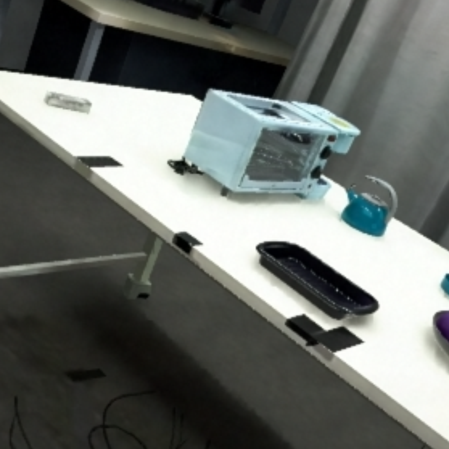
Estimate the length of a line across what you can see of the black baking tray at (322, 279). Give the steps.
Real span: about 24.5 cm
Opposite edges: (262, 242), (363, 315)
Span in pixels = sqrt((363 - 262)^2 + (315 - 242)^2) = 125 px
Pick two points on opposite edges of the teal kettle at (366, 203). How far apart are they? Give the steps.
Real span: about 13.5 cm
Opposite edges: (347, 194), (392, 216)
Span in pixels = sqrt((392 - 347)^2 + (216 - 194)^2) = 50 px
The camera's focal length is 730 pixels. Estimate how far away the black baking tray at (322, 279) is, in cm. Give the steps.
Depth = focal length * real span / span in pixels = 730 * 24.5 / 125 = 143.1 cm
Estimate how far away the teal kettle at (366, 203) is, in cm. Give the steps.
Depth = focal length * real span / span in pixels = 730 * 13.5 / 50 = 197.1 cm
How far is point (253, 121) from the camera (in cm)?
160.7
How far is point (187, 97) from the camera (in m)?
2.491
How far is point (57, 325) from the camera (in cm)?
234.5
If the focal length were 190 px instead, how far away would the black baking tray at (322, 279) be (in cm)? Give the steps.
Depth = focal length * real span / span in pixels = 190 * 24.5 / 125 = 37.2 cm
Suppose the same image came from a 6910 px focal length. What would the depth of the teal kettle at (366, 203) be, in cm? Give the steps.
Depth = focal length * real span / span in pixels = 6910 * 13.5 / 50 = 1865.7 cm
